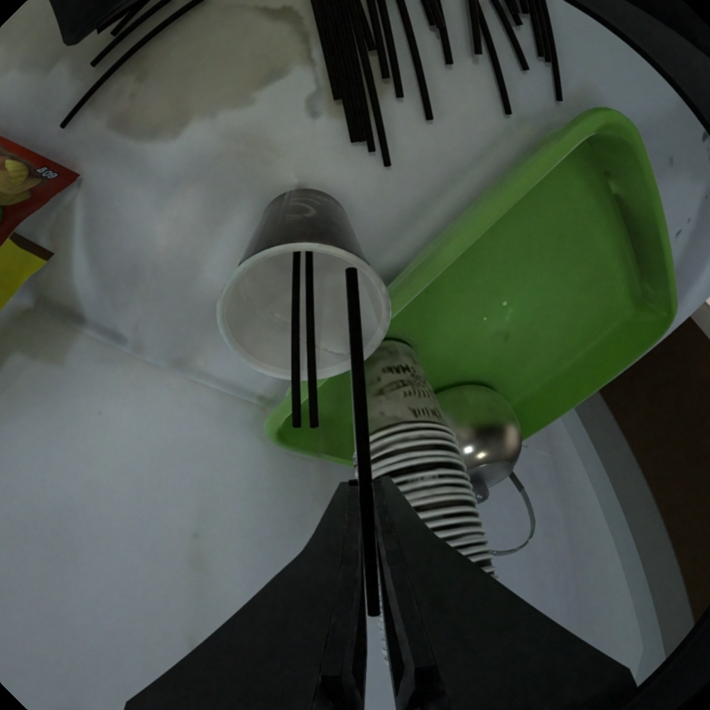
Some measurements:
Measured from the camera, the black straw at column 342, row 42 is 11.0 cm away.
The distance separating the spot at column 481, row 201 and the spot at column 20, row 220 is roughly 26.6 cm.
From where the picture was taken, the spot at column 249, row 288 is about 16.2 cm away.
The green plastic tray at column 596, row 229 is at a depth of 20.0 cm.
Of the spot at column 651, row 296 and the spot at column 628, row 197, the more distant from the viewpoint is the spot at column 651, row 296.
